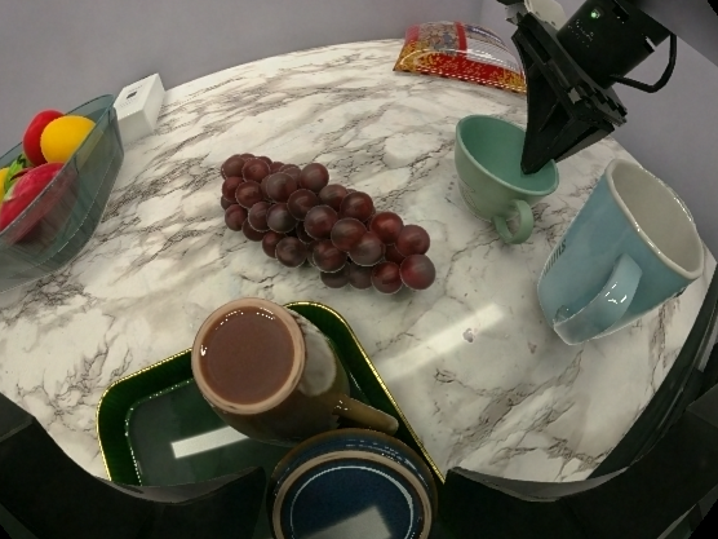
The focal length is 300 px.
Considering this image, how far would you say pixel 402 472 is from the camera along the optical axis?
80 millimetres

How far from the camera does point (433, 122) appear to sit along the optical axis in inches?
12.67

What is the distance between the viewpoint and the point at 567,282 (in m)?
0.152

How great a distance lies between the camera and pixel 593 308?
0.102 meters

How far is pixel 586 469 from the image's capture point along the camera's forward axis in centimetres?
13.4

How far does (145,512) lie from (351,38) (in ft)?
2.264

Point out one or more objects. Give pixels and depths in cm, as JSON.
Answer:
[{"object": "teal basin", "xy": [66, 217], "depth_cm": 17.4}, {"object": "dark red grapes", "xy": [376, 234], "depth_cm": 17.7}, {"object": "red snack bag", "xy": [486, 62], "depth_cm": 37.4}, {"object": "dark blue mug", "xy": [320, 485], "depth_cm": 7.9}, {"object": "light blue mug", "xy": [612, 255], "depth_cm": 11.3}, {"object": "brown mug", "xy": [278, 375], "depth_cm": 9.2}]

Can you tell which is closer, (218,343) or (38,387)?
(218,343)

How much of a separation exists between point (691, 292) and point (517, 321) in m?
0.279

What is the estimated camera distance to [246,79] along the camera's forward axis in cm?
39.9

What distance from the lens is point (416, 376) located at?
0.177m

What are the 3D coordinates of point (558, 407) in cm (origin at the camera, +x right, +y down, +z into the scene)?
(13.6, 9.5, 16.1)

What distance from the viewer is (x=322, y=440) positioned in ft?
0.335

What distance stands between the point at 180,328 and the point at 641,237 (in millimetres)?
277

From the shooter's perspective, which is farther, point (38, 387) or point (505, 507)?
point (38, 387)

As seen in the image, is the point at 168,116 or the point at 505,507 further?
the point at 168,116

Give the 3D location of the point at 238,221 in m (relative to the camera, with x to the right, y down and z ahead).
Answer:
(-0.094, -0.037, 0.220)

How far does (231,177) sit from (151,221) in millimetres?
104
